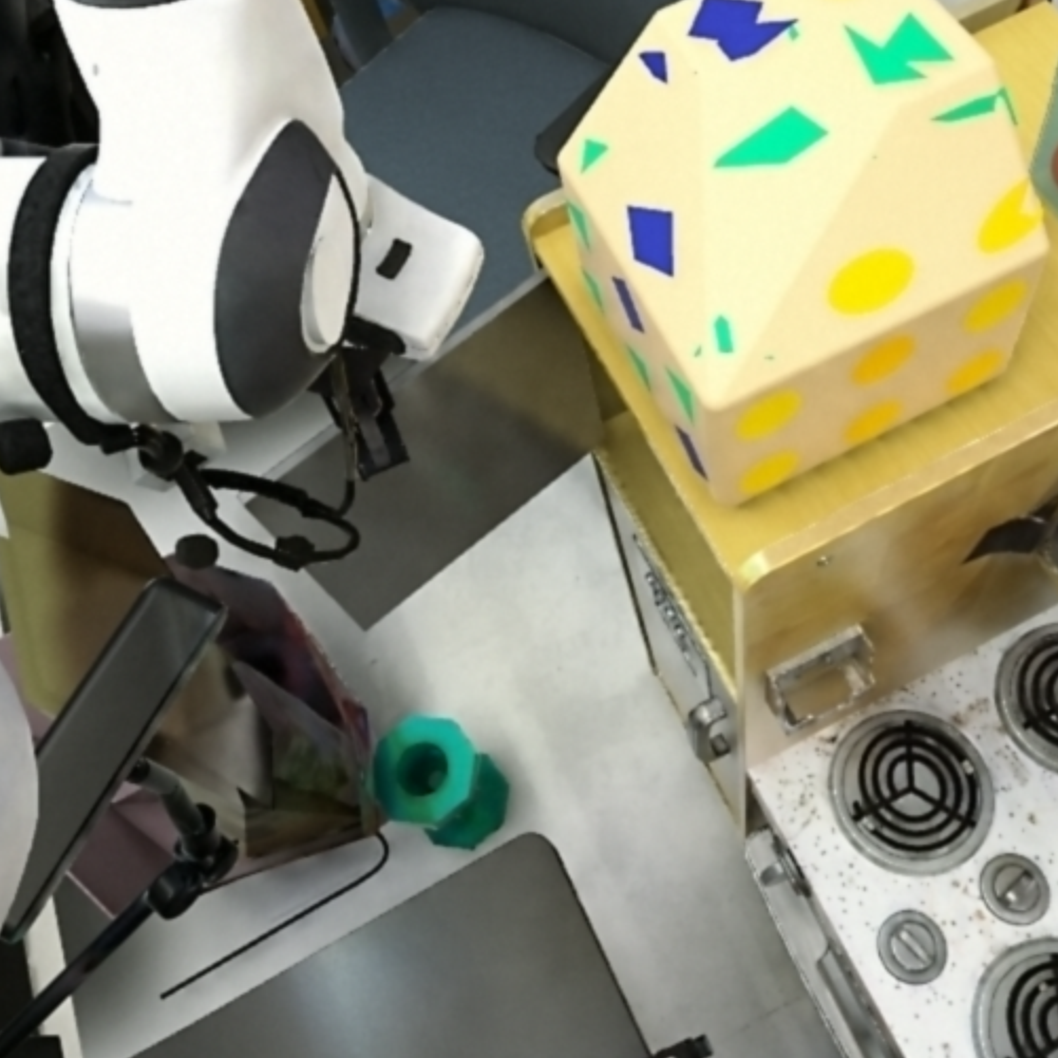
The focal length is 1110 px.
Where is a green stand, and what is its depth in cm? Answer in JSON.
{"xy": [467, 792], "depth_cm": 132.5}
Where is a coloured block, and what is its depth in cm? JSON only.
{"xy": [828, 178], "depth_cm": 48.6}
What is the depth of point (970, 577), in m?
0.760
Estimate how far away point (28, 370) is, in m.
0.361
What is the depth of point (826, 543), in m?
0.562
